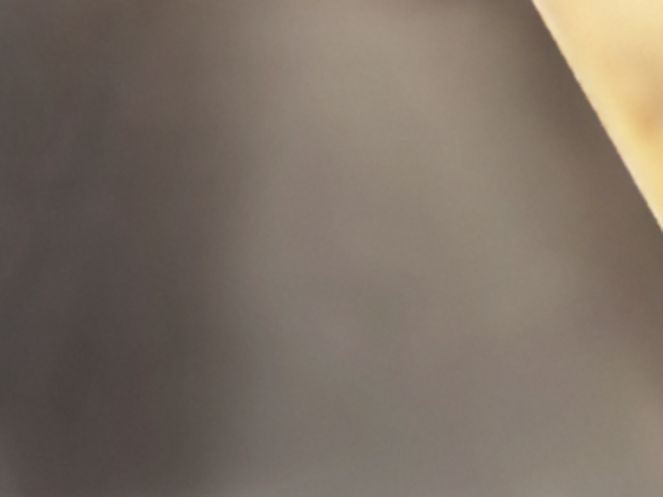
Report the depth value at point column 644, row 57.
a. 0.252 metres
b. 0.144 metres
a
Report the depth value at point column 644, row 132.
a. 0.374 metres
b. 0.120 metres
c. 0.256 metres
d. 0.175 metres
c
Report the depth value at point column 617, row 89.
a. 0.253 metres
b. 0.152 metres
a
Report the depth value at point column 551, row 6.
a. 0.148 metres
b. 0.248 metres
b
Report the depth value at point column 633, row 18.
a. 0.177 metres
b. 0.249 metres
b
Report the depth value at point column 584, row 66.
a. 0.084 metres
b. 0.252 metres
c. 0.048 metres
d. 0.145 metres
b
